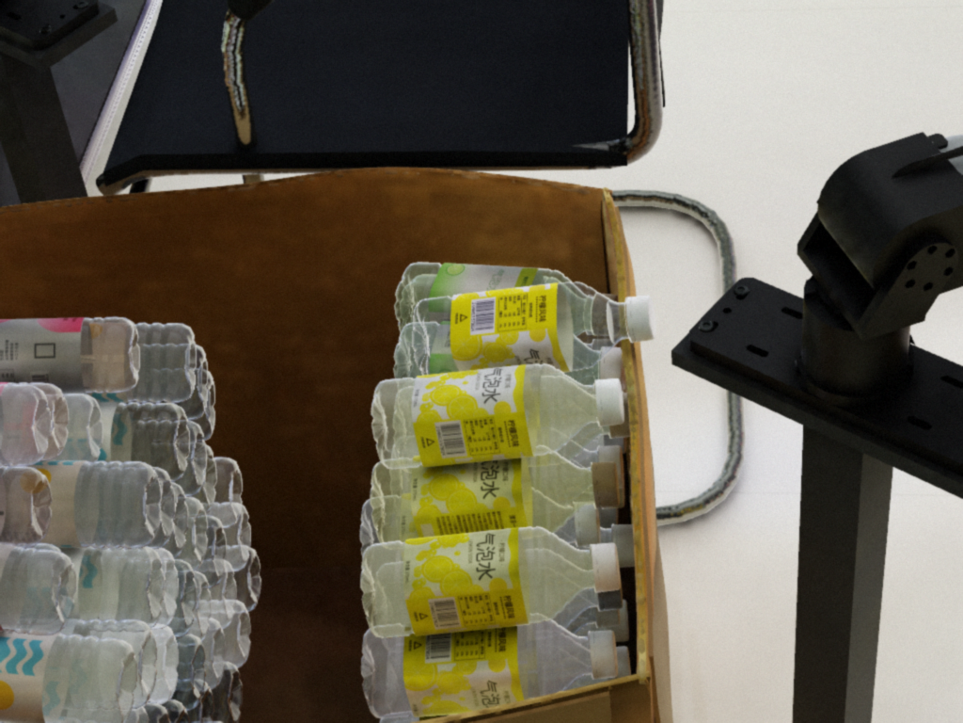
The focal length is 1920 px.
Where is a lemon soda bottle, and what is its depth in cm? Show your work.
Pixel: (449, 564)
Edges: (364, 592), (593, 568)
Span in the image = sqrt((593 - 364)**2 + (592 - 568)**2) = 230 px
True span ~ 15.0 cm
Depth = focal length * true span / span in the image = 1920 * 15.0 / 230 = 125.2 cm
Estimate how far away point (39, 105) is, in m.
1.61
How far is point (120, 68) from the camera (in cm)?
227.5
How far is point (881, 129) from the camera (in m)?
2.20
